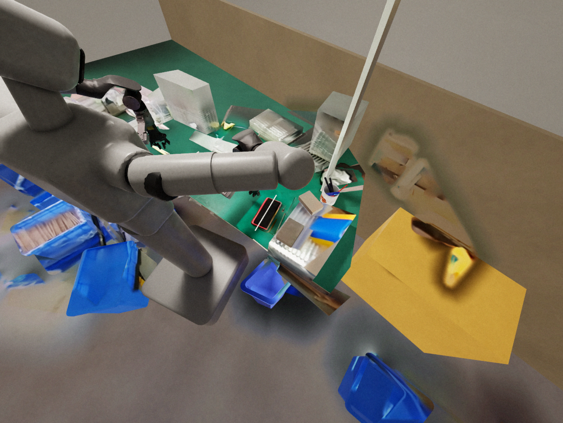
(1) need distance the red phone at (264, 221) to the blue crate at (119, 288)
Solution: about 927 millimeters
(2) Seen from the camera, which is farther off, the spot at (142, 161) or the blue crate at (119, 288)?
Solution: the blue crate at (119, 288)
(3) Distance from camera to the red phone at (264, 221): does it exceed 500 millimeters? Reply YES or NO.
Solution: YES
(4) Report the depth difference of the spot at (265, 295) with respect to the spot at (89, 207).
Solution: about 538 millimeters
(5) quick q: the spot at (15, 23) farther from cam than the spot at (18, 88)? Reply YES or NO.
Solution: NO
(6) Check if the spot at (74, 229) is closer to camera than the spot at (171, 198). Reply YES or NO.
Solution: NO
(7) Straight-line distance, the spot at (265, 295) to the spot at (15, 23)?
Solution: about 1028 millimeters
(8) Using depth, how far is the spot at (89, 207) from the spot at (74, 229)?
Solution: about 1165 millimeters
